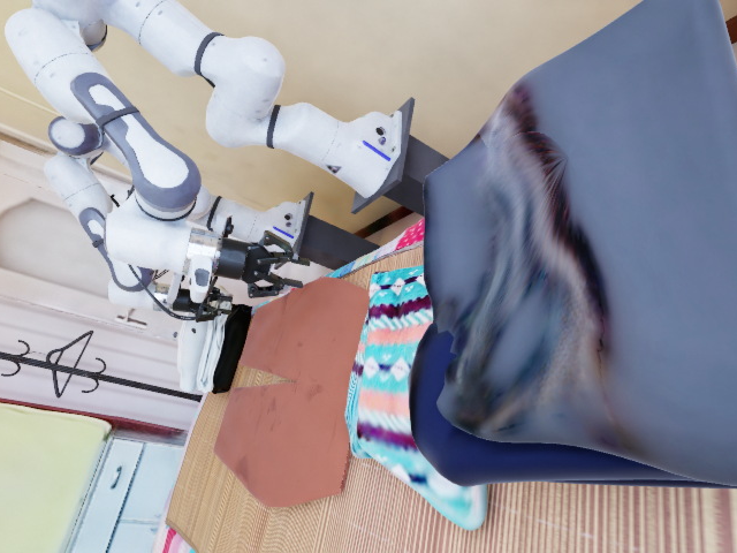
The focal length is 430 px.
Query: I want the depth gap: how far behind the folded white sweatshirt at (191, 360) is the black metal coat stand at (16, 360)?
a. 167.5 centimeters
b. 82.7 centimeters
Result: b
Query: Please give distance of the folded white sweatshirt at (191, 360) from the black metal coat stand at (16, 360).
a. 231.8 centimeters
b. 152.6 centimeters
Result: b
Query: Hey, which is nearer the camera, the folded dark fabric at (679, 272) or pixel (23, 81)?
a. pixel (23, 81)
b. the folded dark fabric at (679, 272)
Result: b
Query: Distance of the folded dark jumper at (455, 452) from the lens?
a. 34.0 centimeters
b. 12.9 centimeters
c. 20.9 centimeters
Result: a
Query: If you measured straight from pixel (560, 373) to the folded dark jumper at (455, 452) with a ruler, what would you get?
a. 13.0 centimeters
b. 25.5 centimeters
Result: a
Query: Give an estimate of the distance between the folded dark fabric at (679, 272) and pixel (475, 546).
a. 22.9 centimeters
b. 64.8 centimeters
c. 38.5 centimeters
d. 109.0 centimeters
Result: c
Query: Depth reading at pixel (675, 270)?
a. 20.3 centimeters
b. 9.6 centimeters
c. 4.5 centimeters
d. 43.2 centimeters
Result: a
